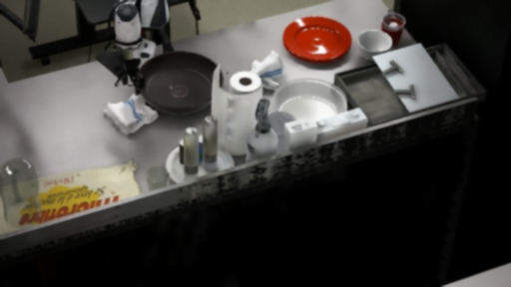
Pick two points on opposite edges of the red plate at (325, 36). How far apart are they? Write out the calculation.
True size ≈ 25.9 cm
Opposite edges: (283, 38), (352, 38)
Size in the image = 352 - 283 = 69 px
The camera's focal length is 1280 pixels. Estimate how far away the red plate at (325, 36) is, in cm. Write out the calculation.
Depth = focal length · true size / size in the image = 1280 · 25.9 / 69 = 480.5 cm
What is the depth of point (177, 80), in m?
4.655
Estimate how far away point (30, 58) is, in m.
6.147
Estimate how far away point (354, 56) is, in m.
4.791
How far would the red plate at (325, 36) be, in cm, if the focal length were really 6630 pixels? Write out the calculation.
Depth = focal length · true size / size in the image = 6630 · 25.9 / 69 = 2488.7 cm
